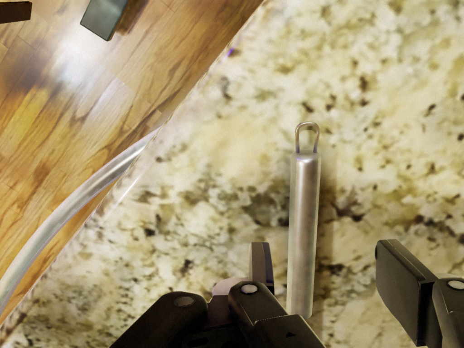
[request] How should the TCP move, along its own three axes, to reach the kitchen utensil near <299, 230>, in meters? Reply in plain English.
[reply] Using the gripper's own axes, the move from the fingertips to the kitchen utensil near <299, 230> is 0.004 m right, 0.020 m down and 0.093 m forward.
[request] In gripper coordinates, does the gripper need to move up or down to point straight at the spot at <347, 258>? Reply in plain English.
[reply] For pointing at the spot at <347, 258>, the required vertical shift in the end effector's frame is down.
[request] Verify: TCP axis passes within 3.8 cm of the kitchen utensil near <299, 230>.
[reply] yep
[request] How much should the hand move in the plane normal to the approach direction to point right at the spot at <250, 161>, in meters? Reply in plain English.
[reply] To center the spot at <250, 161> on the tool axis, the gripper moves 0.026 m left and 0.021 m up.
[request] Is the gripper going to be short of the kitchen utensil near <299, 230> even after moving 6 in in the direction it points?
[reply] nope
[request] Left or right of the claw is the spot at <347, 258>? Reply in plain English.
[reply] The side of the gripper that the spot at <347, 258> is on is the right.
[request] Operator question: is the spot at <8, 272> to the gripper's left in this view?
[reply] yep
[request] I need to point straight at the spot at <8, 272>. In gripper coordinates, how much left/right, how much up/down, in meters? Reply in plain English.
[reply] The alignment correction needed for the spot at <8, 272> in gripper coordinates is 0.274 m left and 0.122 m down.
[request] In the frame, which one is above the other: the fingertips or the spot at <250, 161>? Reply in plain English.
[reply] In the frame, the spot at <250, 161> is above the fingertips.
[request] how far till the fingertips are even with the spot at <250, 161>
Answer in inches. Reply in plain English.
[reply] The remaining forward travel before the fingers are even with the spot at <250, 161> is 4.1 in.
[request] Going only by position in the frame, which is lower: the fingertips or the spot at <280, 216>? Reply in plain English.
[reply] In the frame, the fingertips appear lower than the spot at <280, 216>.
